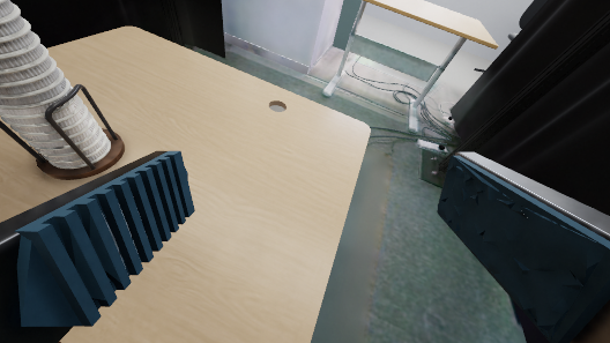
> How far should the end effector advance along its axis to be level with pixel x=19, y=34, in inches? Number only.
7.1
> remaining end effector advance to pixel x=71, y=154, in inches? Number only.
8.8
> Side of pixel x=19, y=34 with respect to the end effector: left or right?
left
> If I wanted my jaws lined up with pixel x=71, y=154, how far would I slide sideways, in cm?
left 36.3
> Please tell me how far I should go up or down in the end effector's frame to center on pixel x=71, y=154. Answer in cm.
down 7.5
